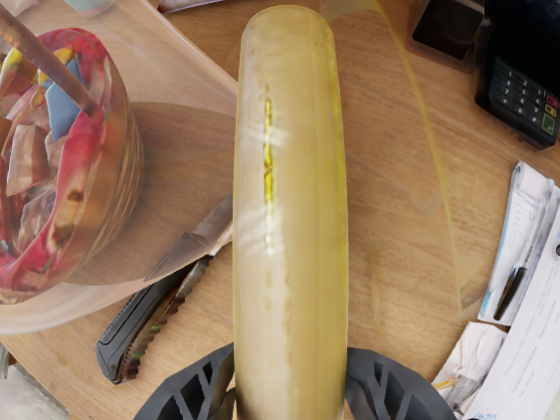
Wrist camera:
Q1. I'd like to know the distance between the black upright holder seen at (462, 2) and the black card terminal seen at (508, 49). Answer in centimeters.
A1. 5.2 centimeters

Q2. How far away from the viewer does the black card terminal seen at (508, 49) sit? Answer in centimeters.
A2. 14.6 centimeters

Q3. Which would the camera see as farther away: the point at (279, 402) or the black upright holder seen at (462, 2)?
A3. the black upright holder seen at (462, 2)

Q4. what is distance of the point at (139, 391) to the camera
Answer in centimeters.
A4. 17.8 centimeters

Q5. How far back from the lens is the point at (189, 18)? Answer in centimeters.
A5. 21.6 centimeters

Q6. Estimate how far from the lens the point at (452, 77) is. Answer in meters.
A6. 0.183 meters

